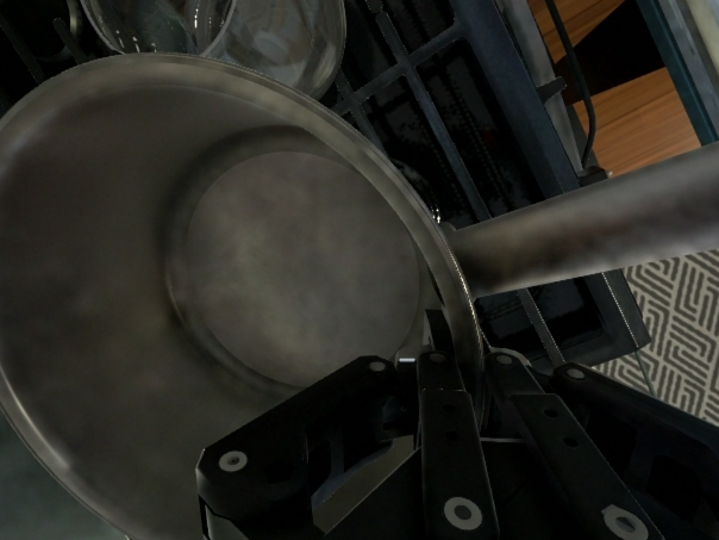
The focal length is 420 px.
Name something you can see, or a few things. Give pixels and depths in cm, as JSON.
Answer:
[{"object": "stove", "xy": [502, 90], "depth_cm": 31.9}]

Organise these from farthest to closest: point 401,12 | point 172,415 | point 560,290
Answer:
point 560,290 → point 401,12 → point 172,415

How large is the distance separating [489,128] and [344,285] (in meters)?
0.230

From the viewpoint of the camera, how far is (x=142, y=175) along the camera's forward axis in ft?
0.635

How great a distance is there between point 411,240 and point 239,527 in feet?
0.493

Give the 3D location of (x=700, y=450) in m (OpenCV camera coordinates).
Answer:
(0.074, 0.039, 0.089)

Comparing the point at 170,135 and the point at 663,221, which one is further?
the point at 170,135

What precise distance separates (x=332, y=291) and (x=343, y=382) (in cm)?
11.6

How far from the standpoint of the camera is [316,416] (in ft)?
0.319

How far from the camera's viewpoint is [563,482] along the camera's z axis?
7.5 centimetres

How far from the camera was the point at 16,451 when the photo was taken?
15.73 inches

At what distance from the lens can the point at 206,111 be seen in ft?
0.516

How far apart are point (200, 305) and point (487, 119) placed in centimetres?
28.1

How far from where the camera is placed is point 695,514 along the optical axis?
88 millimetres

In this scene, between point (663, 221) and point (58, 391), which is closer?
point (663, 221)

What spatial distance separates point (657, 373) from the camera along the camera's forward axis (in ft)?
4.122

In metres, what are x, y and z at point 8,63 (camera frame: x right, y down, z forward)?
(-0.400, -0.235, 0.483)

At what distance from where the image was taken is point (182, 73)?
0.110m
